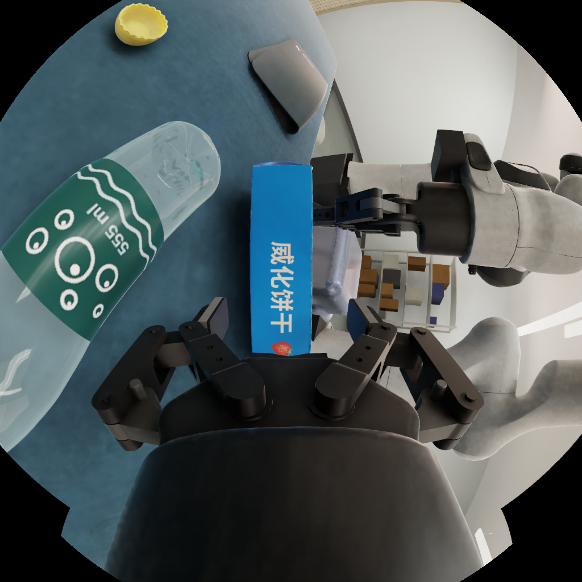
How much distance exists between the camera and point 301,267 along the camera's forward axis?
0.577 feet

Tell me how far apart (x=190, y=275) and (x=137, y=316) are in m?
0.058

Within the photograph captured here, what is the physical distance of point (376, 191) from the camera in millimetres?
165

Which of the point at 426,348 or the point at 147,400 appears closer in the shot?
the point at 147,400

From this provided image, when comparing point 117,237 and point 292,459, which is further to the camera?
point 117,237

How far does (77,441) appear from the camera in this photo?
0.084 meters

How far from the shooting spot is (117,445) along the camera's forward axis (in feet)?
0.368

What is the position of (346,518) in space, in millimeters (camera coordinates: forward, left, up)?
(16, -6, -25)

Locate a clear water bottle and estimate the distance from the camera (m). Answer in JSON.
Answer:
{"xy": [57, 265], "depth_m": 0.050}

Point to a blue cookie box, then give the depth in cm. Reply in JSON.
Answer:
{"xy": [270, 224], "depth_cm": 17.1}

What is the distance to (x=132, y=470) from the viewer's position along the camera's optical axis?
117 millimetres

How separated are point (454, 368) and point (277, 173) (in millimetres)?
171

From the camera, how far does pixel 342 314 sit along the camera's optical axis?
23.85 inches

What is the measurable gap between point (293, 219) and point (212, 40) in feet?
0.778

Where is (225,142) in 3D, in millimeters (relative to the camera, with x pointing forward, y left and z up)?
(191, 65, 148)

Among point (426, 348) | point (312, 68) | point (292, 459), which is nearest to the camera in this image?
point (292, 459)

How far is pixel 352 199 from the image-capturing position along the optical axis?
0.189 m

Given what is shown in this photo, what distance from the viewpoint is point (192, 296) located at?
0.184 metres

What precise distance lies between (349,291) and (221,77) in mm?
487
